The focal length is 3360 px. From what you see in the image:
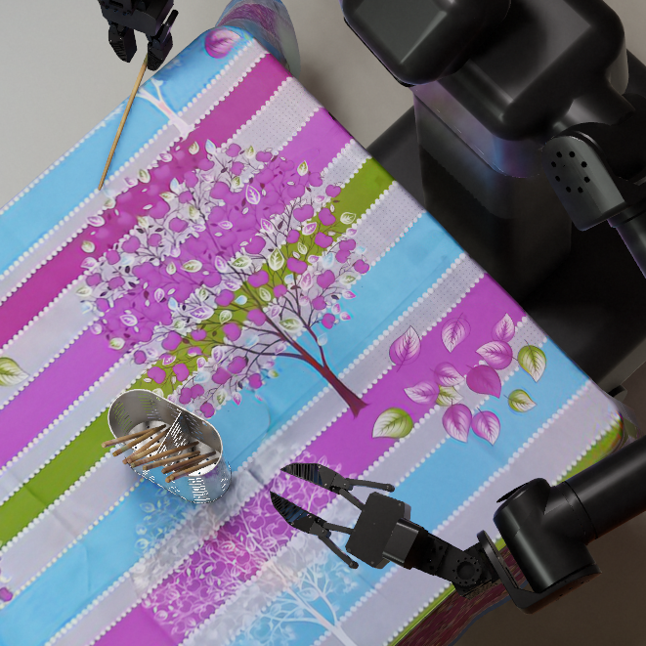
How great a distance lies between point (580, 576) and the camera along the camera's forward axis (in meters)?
3.750

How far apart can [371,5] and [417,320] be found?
653mm

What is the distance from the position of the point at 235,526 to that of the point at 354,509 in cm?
15.0

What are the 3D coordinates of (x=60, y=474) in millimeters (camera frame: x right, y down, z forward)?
(-330, 190, 4218)

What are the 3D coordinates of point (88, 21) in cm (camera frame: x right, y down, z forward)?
(-36.0, -46.2, 514.3)

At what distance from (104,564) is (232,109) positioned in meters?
0.619

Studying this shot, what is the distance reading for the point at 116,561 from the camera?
418.1 centimetres

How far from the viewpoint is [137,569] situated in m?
4.176

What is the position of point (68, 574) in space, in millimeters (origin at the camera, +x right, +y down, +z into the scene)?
(-316, 313, 4180)

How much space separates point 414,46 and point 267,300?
2.196 ft

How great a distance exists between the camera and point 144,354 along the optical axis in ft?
13.965

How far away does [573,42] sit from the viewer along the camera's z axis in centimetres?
377.3

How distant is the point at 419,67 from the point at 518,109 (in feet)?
0.460

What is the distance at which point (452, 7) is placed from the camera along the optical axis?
3.646 meters

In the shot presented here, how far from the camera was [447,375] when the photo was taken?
4.223 m

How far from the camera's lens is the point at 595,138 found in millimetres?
3745

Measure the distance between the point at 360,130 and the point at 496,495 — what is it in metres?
1.032

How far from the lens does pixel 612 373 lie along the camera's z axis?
4.712m
